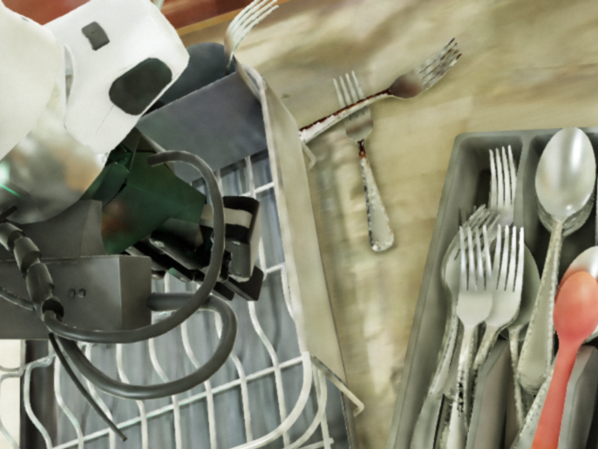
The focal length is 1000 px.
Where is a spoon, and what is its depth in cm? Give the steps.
Position in the image: (572, 153)
Opposite edges: (517, 375), (577, 128)
Span in the image = √((577 - 517)² + (375 - 128)²) = 254 px
Actual span ≈ 19.4 cm
Distance = focal length · actual span / span in the image = 1000 · 19.4 / 254 = 76.4 cm
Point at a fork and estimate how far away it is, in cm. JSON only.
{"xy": [457, 440], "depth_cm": 70.9}
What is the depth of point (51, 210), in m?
0.489
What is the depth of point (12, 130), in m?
0.448
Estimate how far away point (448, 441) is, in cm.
71.3
